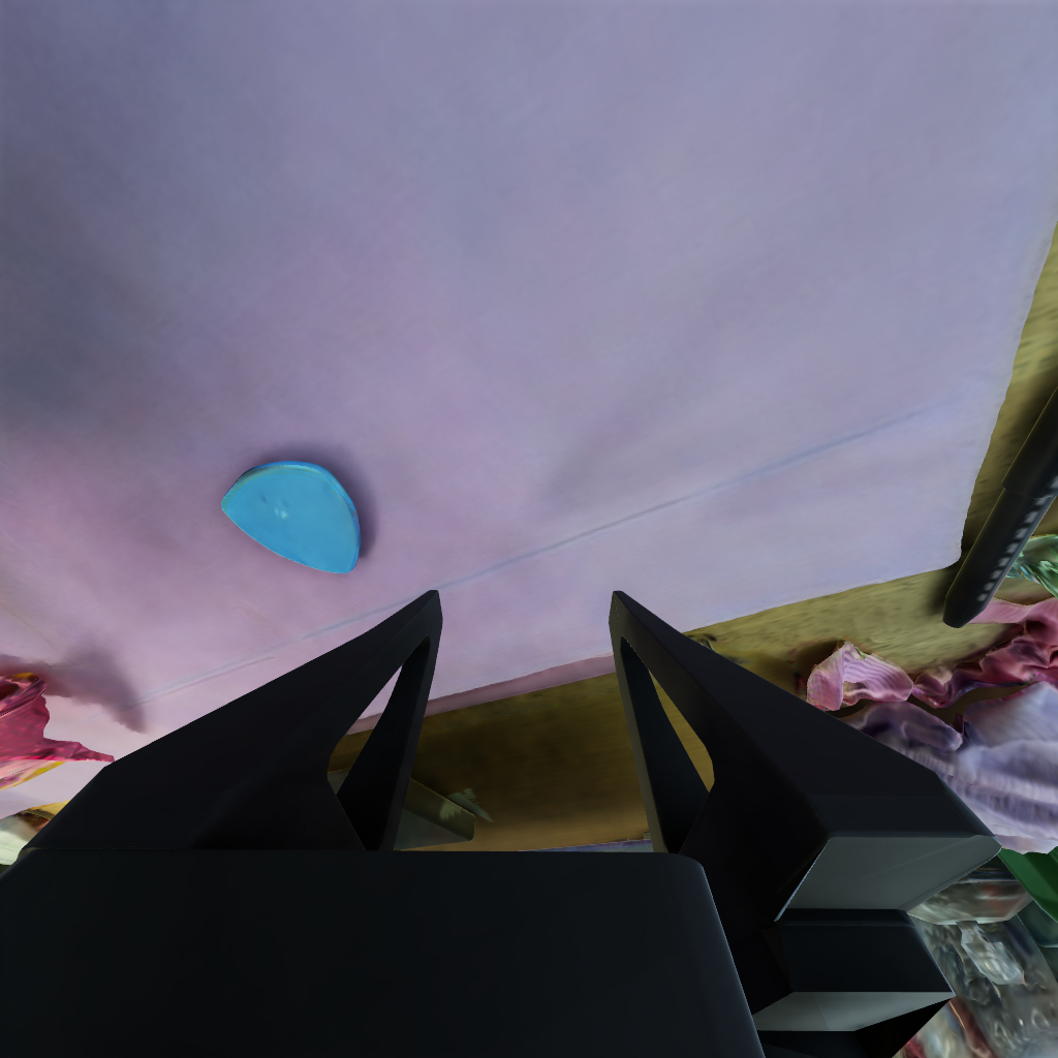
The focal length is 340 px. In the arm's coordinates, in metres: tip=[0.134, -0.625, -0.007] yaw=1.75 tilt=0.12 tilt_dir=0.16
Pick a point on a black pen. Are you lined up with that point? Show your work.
Black pen: pixel (992, 552)
Spot straight below the gripper: (526, 552)
Offset right in the image ≈ 0.177 m
Offset up in the image ≈ 0.006 m
Image right, in the arm's axes = (cos(yaw), sin(yaw)) = (cos(1.75), sin(1.75)) = (-0.178, 0.984)
Image up, in the arm's axes = (-sin(yaw), cos(yaw)) = (-0.984, -0.178)
Move = offset right × image right + offset up × image up = 0.177 × (-0.178, 0.984) + 0.006 × (-0.984, -0.178) = (-0.037, 0.173) m
New position = tip + move = (0.134, -0.625) + (-0.037, 0.173) = (0.097, -0.452) m
Distance to move = √((-0.037)² + 0.173²) = 0.177 m
Lined up (within 0.02 m)? 0.177 ≥ 0.02, so no
